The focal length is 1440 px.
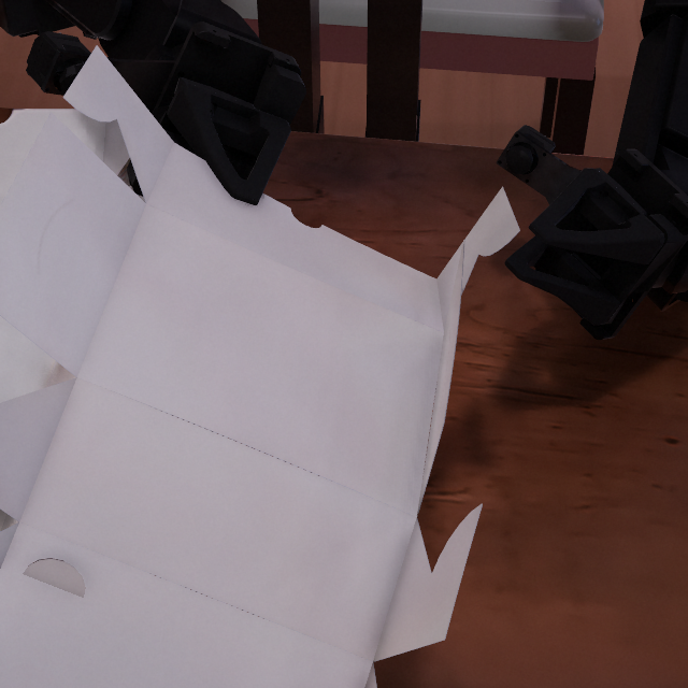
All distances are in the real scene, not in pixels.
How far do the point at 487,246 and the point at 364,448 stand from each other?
5.63 inches

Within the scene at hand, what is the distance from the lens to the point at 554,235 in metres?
0.795

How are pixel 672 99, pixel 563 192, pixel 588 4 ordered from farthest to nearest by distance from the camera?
1. pixel 588 4
2. pixel 672 99
3. pixel 563 192

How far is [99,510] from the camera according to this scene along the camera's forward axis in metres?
0.586

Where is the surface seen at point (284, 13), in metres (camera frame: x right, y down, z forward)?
(-0.051, -0.282, 1.225)

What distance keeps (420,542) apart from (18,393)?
377mm

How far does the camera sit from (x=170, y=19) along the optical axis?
2.788ft

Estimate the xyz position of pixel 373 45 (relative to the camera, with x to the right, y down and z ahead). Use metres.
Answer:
(0.026, -0.258, 1.243)

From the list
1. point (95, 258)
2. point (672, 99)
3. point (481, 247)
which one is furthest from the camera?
point (672, 99)

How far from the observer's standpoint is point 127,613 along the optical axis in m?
0.575

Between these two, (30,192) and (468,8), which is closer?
(30,192)

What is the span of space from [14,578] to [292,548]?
0.383 ft

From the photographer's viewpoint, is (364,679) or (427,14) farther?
(427,14)

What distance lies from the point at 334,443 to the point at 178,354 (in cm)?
8.0

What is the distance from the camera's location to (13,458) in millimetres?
573

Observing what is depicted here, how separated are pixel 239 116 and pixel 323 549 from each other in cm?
27.8

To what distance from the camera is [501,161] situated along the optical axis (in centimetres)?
91.7

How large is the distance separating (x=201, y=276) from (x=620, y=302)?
0.948ft

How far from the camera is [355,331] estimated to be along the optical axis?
0.693 metres

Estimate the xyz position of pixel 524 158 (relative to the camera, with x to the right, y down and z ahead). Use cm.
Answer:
(11.2, -11.6, 89.6)

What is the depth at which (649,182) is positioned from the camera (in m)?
0.853

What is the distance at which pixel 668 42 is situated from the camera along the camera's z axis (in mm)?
996
